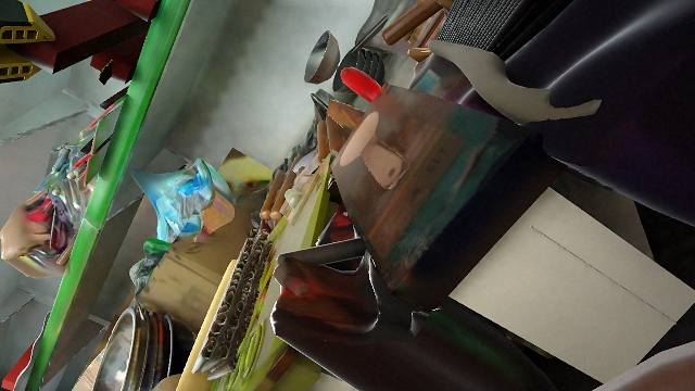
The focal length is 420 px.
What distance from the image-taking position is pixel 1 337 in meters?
1.65

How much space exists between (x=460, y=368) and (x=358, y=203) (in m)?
0.15

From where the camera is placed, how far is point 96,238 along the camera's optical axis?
842 millimetres

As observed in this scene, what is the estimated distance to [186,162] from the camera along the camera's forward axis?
107.5 cm

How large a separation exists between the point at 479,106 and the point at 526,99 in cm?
8.8

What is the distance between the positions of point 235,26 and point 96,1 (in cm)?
35.1

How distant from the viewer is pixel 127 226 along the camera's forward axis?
1.22 metres

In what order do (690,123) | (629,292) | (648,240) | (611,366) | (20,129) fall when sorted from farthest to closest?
(20,129), (648,240), (611,366), (629,292), (690,123)

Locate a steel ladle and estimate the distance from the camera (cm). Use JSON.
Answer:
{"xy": [329, 60], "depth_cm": 65.9}

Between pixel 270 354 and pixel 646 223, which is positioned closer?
pixel 270 354

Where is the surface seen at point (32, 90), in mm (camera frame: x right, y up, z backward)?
(-662, 220, -873)

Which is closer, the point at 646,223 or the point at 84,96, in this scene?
the point at 646,223

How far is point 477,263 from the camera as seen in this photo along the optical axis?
0.26 metres

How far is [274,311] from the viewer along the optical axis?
1.017ft

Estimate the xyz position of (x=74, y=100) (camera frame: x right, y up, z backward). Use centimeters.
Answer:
(-65.6, 22.8, -100.0)

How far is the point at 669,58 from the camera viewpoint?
0.17 meters

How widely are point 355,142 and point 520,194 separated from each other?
25.3 cm

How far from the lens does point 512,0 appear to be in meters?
0.33
